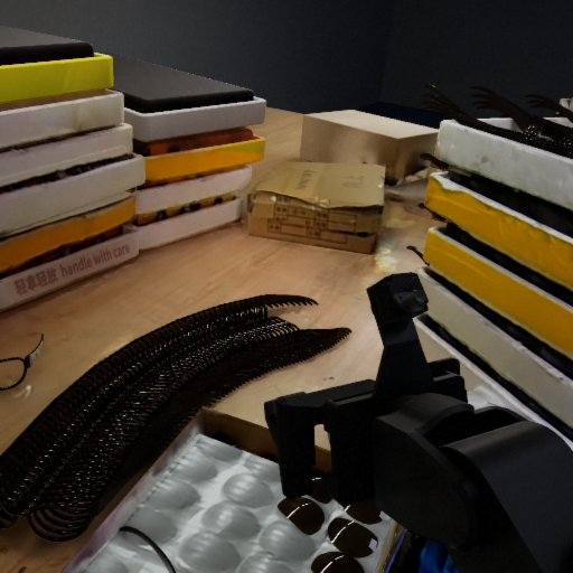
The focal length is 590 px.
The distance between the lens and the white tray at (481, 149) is 817 mm.
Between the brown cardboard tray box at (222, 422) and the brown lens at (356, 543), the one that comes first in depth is the brown lens.
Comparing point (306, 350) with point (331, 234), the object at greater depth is point (331, 234).
